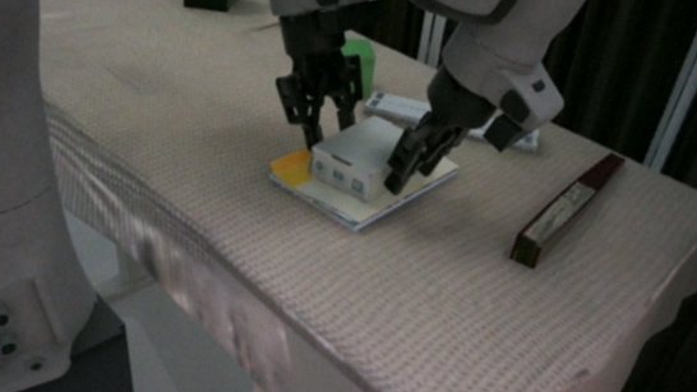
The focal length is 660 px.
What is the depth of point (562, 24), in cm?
59.3
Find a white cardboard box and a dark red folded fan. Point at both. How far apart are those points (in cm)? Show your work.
White cardboard box: pixel (356, 151), depth ~ 78.4 cm
Dark red folded fan: pixel (536, 236), depth ~ 71.5 cm
Offset across the image ~ 22.1 cm
Depth offset = 78.4 - 71.5 = 6.9 cm
Total distance = sqrt(offset across the image**2 + depth offset**2) = sqrt(22.1**2 + 6.9**2) = 23.2 cm
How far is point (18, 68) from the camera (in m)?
0.418
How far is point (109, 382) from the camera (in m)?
0.609
